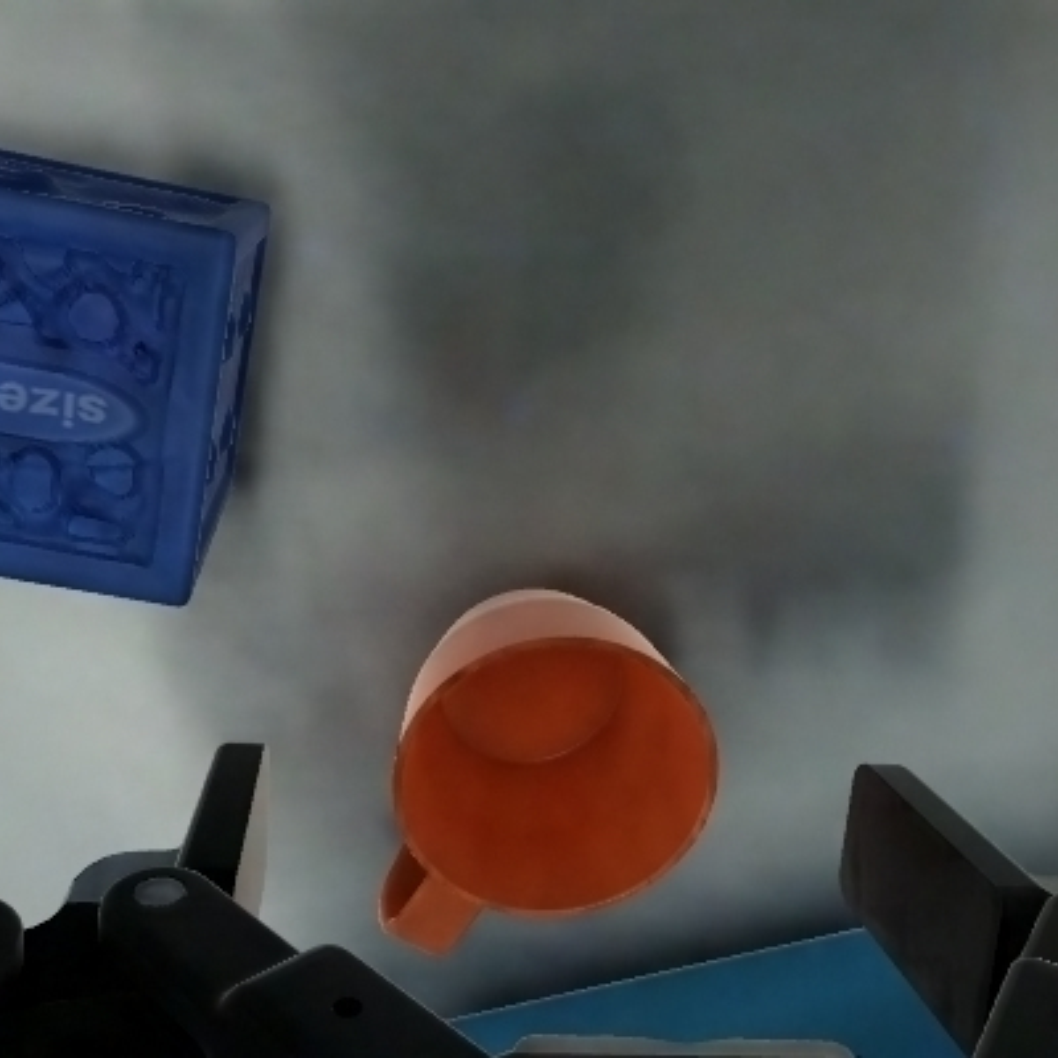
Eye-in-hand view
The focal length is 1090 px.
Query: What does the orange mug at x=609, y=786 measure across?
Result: ~5.5 cm.
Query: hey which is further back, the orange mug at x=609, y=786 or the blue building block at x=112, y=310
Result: The orange mug.
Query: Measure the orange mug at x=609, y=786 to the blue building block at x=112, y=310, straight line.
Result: ~13.2 cm.
